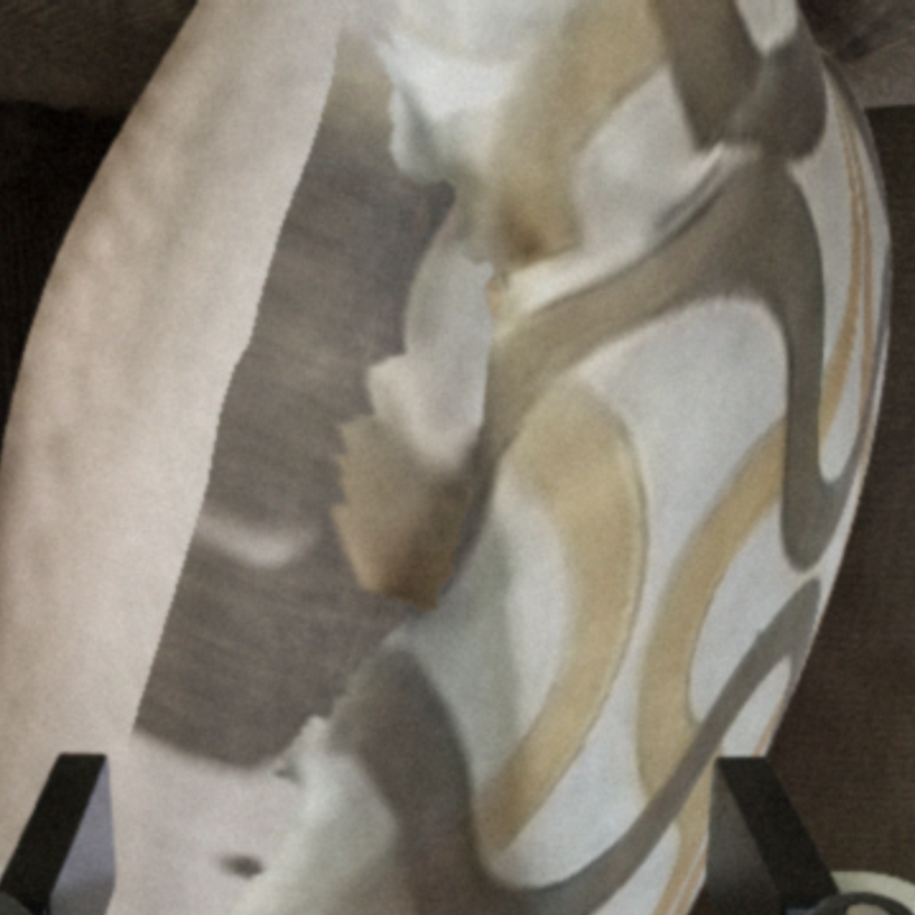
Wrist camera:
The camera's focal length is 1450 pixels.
Query: Should the TCP slide left or right to align with the spot at pixel 638,345?
(A) right
(B) left
Result: A
Query: From the fingertips, how far forward (along the gripper axis) is the spot at pixel 638,345?
(A) 2.9cm
(B) 5.1cm
Result: B
Query: Where is the spot at pixel 638,345 vertically relative to where my hand is pointing, in the wrist camera image?
(A) down 5.5cm
(B) up 5.5cm
Result: B
Query: In the tool frame, what's the up-or-down component of the offset to the spot at pixel 347,416 from the tool axis?
(A) down 5.1cm
(B) up 5.1cm
Result: B
Query: How far ahead of the fingertips is the spot at pixel 347,416, measured along the gripper's pointing direction?
Result: 1.7cm
